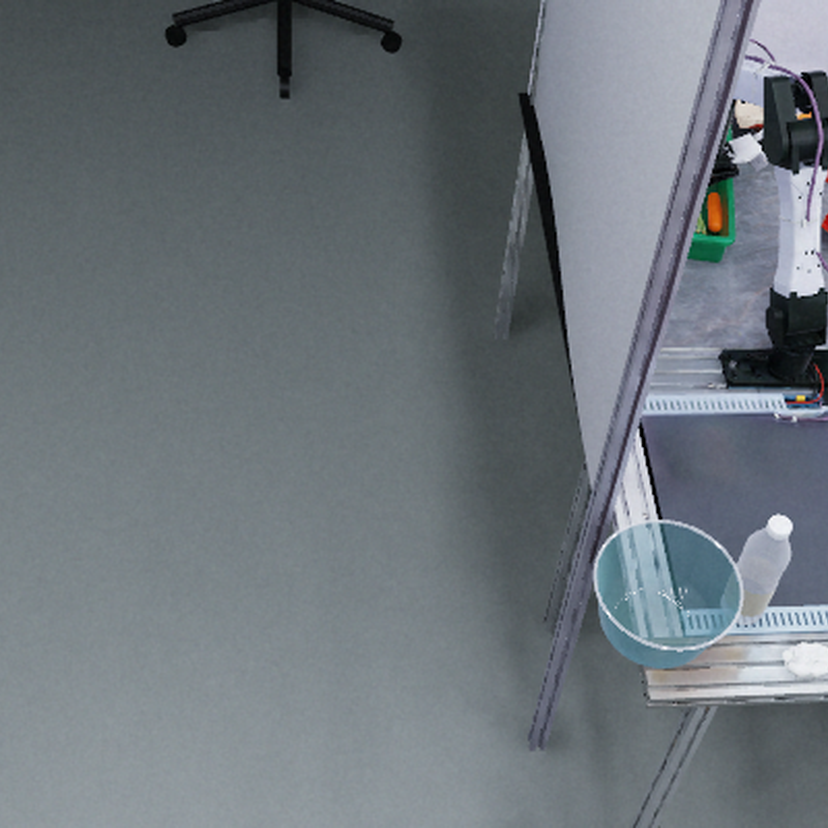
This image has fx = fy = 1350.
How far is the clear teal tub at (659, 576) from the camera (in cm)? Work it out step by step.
True size ≈ 19.7 cm
Opposite edges: (668, 520), (668, 668)
Size in the image = 668 - 520 = 148 px
Depth = focal length * true size / size in the image = 1350 * 19.7 / 148 = 179.7 cm
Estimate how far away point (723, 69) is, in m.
1.35
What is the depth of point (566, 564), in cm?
248.6
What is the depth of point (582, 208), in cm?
212.1
